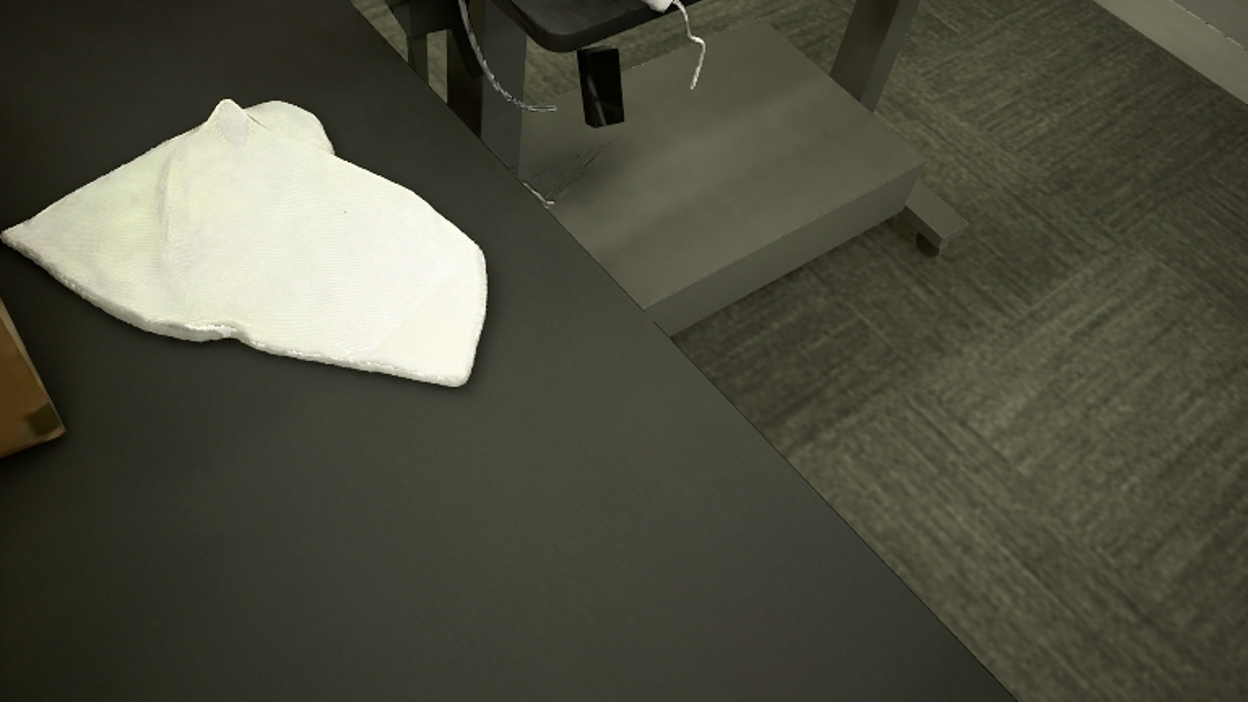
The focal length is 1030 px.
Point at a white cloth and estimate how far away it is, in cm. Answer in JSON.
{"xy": [208, 267], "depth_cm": 75.6}
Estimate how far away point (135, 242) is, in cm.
76.8
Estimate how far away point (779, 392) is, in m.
1.671
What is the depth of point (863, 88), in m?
1.780
